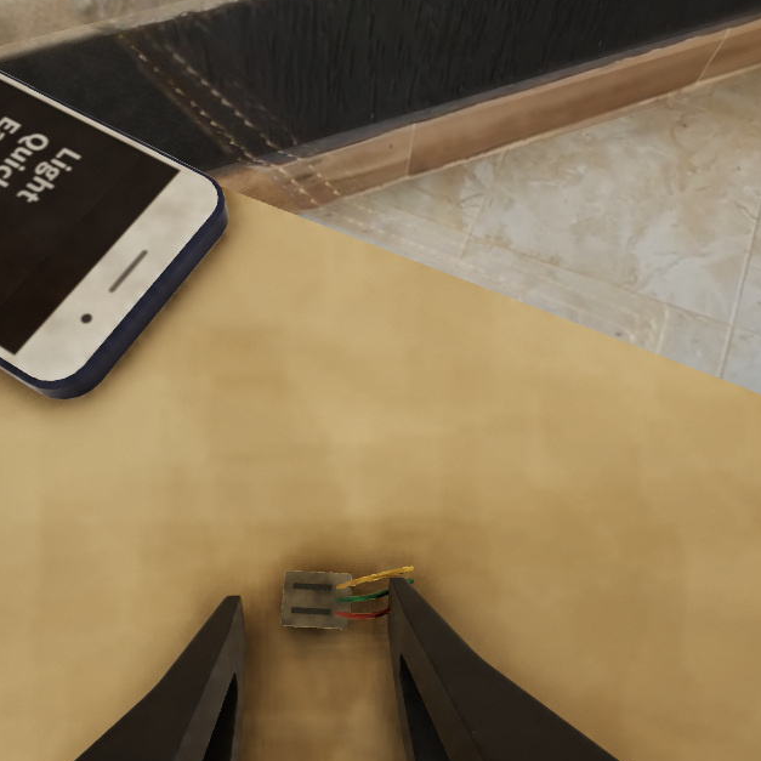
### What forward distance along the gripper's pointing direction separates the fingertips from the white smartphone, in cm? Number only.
6.6

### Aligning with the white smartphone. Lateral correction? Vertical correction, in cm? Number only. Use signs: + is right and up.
(-7.6, 6.2)

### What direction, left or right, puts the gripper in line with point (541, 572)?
right

